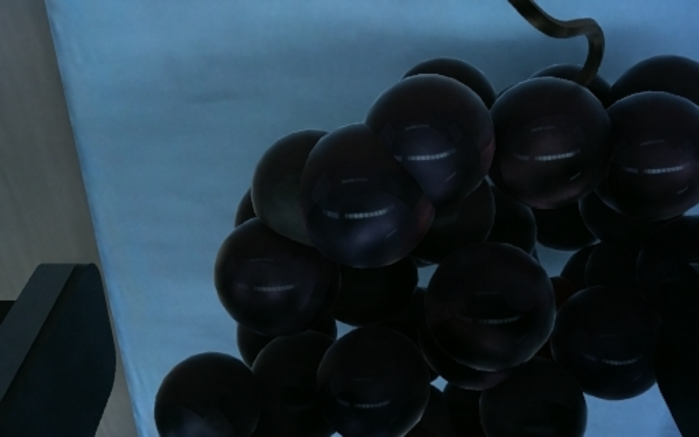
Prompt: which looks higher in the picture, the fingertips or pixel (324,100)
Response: pixel (324,100)

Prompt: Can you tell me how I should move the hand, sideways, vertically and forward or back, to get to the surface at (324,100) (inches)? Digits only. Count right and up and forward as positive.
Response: -0.4, 0.2, 2.5

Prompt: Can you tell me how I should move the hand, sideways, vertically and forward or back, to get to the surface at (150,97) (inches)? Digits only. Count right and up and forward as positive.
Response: -1.9, 0.2, 2.7

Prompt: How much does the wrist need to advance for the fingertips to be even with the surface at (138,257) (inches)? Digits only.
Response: 2.7

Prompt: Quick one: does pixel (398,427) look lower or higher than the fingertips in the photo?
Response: lower

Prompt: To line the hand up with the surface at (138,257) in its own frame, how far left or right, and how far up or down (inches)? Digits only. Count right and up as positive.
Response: -2.3, -1.5

